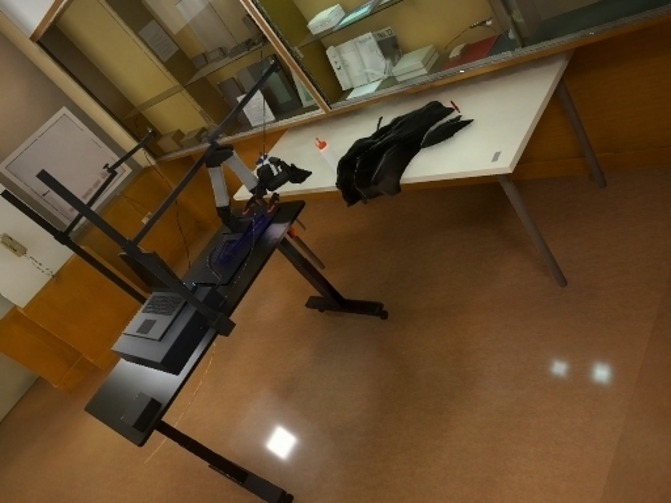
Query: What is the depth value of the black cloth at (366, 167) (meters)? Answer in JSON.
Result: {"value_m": 2.26}
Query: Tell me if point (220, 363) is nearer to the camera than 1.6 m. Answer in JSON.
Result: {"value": false}
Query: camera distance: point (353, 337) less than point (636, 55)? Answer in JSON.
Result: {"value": false}
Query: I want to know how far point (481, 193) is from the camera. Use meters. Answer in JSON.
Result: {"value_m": 3.00}
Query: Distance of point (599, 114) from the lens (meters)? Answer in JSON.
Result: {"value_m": 2.32}
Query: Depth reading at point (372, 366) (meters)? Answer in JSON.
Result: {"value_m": 2.59}
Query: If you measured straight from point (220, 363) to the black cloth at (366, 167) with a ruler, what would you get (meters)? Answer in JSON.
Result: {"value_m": 1.86}
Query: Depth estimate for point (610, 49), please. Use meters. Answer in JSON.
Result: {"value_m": 2.06}
